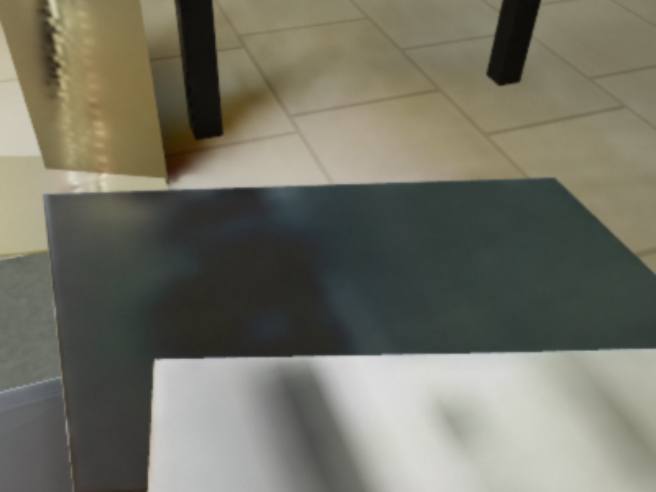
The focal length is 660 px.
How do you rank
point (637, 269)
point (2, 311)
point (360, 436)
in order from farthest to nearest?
point (2, 311), point (637, 269), point (360, 436)

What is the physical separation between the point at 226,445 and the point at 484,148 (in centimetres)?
114.3

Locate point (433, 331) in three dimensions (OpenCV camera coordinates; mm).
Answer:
(22, 18, 137)

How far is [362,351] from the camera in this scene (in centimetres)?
13.2

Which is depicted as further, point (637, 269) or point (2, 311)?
point (2, 311)

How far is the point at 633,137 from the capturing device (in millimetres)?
1203

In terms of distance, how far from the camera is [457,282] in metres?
0.148

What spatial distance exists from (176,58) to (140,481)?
4.432ft

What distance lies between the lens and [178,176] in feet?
3.501

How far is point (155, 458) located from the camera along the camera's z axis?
0.217 ft

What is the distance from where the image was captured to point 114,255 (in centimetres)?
15.0

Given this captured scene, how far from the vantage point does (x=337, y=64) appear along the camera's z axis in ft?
4.477

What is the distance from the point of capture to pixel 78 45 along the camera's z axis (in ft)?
2.950

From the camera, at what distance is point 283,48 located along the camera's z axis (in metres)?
1.410

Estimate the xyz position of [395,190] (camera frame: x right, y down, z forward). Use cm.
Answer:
(1.7, -1.4, 17.1)

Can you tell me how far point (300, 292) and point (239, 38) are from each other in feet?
4.547

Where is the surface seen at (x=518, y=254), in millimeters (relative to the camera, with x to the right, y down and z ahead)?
(44, 2, 155)

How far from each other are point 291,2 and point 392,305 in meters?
1.567

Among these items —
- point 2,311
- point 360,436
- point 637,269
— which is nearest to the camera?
point 360,436

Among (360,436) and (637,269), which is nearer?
(360,436)

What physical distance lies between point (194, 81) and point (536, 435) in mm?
1067

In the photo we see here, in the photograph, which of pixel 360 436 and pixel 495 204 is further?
pixel 495 204
